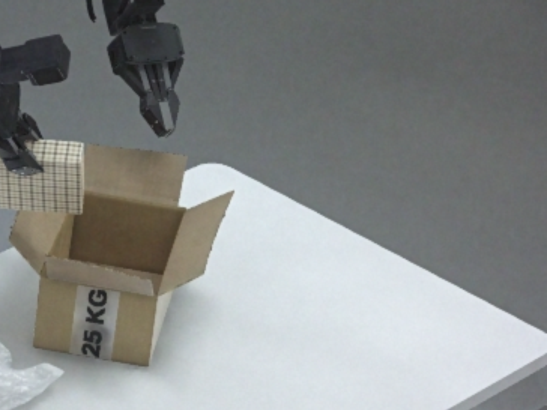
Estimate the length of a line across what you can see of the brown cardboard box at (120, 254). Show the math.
Actual size ≈ 22.7 cm
Endpoints: (15, 216), (189, 280)
Apparent size = √((189 - 15)² + (280 - 216)²) = 185 px
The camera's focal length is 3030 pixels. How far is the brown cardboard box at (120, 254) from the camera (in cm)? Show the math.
Depth = focal length · actual size / apparent size = 3030 · 22.7 / 185 = 371.8 cm
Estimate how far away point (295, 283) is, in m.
3.852
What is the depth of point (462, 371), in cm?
370.9
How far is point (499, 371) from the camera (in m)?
3.718
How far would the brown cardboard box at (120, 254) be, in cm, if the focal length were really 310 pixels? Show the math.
Depth = focal length · actual size / apparent size = 310 · 22.7 / 185 = 38.0 cm
